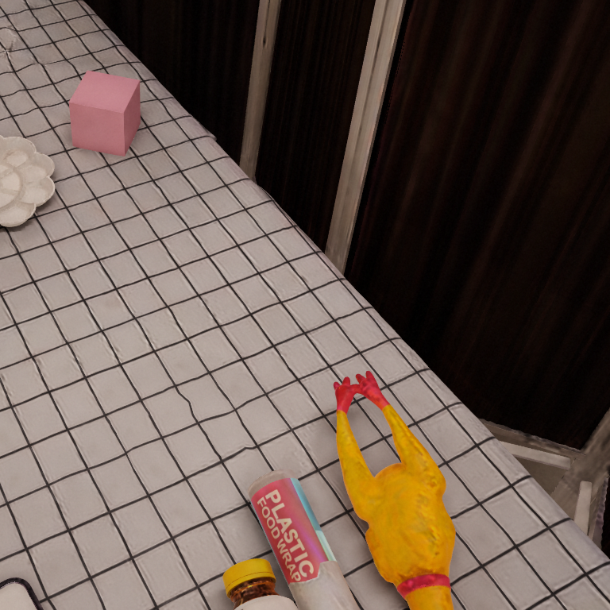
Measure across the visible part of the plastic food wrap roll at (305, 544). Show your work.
Real size ≈ 4.5 cm
Opposite edges: (275, 559), (324, 536)
Apparent size = √((324 - 275)² + (559 - 536)²) = 54 px
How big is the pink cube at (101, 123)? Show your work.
Real size ≈ 9.7 cm
Opposite edges: (97, 151), (111, 74)
Apparent size = √((111 - 97)² + (151 - 74)²) = 78 px
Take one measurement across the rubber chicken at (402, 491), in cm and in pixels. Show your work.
Real size ≈ 8.2 cm
Opposite edges: (354, 510), (443, 476)
Apparent size = √((443 - 354)² + (510 - 476)²) = 95 px
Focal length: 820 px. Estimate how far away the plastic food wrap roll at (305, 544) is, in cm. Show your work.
Distance from the camera = focal length × real size / apparent size = 820 × 4.5 / 54 = 68.3 cm
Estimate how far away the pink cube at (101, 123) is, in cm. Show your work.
Distance from the camera = focal length × real size / apparent size = 820 × 9.7 / 78 = 102.0 cm
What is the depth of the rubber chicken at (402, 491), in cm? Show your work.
Distance from the camera = focal length × real size / apparent size = 820 × 8.2 / 95 = 70.8 cm
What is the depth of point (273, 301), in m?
0.897
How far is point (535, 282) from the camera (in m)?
1.128
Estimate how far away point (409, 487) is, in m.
0.691
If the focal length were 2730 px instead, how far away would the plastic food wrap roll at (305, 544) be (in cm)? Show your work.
Distance from the camera = focal length × real size / apparent size = 2730 × 4.5 / 54 = 227.5 cm
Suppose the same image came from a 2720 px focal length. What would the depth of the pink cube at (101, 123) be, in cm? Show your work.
Distance from the camera = focal length × real size / apparent size = 2720 × 9.7 / 78 = 338.3 cm
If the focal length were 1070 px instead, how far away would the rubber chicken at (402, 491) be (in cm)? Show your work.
Distance from the camera = focal length × real size / apparent size = 1070 × 8.2 / 95 = 92.4 cm
